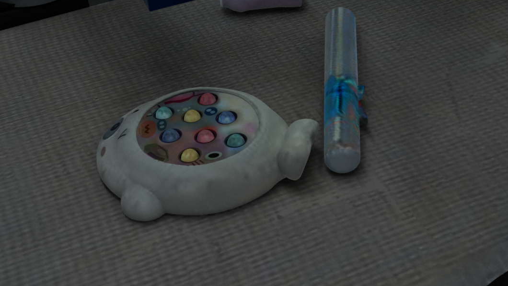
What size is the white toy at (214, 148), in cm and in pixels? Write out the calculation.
Physical size ≈ 25.1 cm
Edge pixels: (96, 162), (314, 138)
Size in the image = √((314 − 96)² + (162 − 138)²) = 219 px
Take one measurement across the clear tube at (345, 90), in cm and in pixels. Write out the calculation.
Physical size ≈ 5.0 cm
Edge pixels: (324, 90), (365, 90)
Size in the image = 365 − 324 = 41 px
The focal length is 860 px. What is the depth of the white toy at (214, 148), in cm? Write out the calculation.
Distance from the camera = focal length × physical size / size in the image = 860 × 25.1 / 219 = 98.6 cm
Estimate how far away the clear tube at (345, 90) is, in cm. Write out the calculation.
Distance from the camera = focal length × physical size / size in the image = 860 × 5.0 / 41 = 104.9 cm
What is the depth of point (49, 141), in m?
1.055
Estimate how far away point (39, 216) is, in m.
0.952
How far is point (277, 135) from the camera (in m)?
0.975
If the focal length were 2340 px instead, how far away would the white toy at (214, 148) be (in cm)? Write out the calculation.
Distance from the camera = focal length × physical size / size in the image = 2340 × 25.1 / 219 = 268.2 cm
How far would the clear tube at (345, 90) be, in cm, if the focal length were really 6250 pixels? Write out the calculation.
Distance from the camera = focal length × physical size / size in the image = 6250 × 5.0 / 41 = 762.2 cm
